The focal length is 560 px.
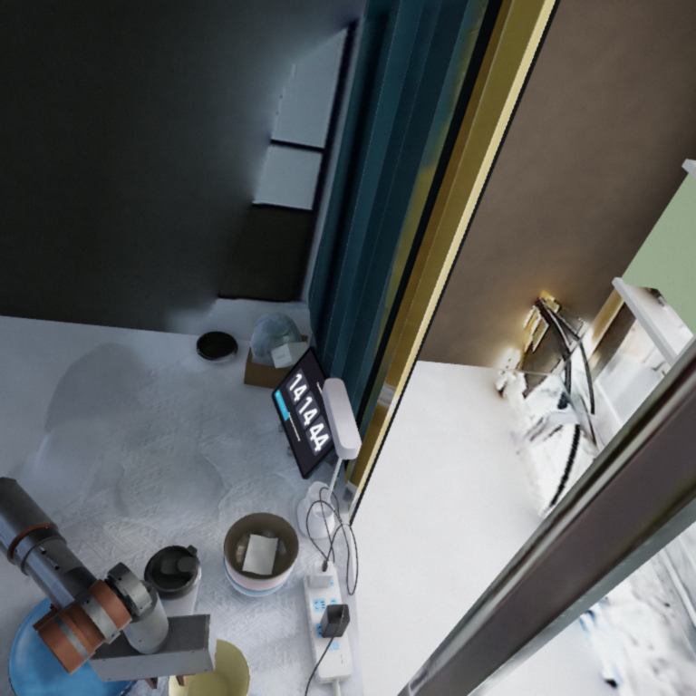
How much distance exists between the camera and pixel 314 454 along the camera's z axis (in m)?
1.17

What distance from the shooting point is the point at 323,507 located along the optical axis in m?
1.10

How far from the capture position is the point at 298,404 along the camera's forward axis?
4.095ft

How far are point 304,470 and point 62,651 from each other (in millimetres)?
665

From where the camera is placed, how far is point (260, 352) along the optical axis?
52.00 inches

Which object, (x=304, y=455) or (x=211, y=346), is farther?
(x=211, y=346)

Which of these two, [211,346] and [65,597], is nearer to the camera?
[65,597]

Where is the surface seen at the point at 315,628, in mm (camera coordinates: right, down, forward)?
(-55, 479, 965)

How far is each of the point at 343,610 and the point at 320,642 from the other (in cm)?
9.8

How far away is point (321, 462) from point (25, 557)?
0.61 m

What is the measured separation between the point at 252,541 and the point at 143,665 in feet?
1.03

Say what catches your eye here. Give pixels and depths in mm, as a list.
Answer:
- white charger [316, 583]: 1001 mm
- white desk lamp [345, 449]: 858 mm
- translucent plastic bag [270, 325]: 1313 mm
- multicolored bowl [261, 546]: 1009 mm
- round black disc [220, 352]: 1411 mm

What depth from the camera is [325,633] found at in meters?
0.94

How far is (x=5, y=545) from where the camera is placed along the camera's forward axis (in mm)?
632

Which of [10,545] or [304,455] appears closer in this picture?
[10,545]

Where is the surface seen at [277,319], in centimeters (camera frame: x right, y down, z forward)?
(-16.5, -6.7, 132.7)

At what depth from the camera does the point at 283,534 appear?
102.8 cm

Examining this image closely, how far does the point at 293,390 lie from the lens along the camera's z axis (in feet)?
4.18
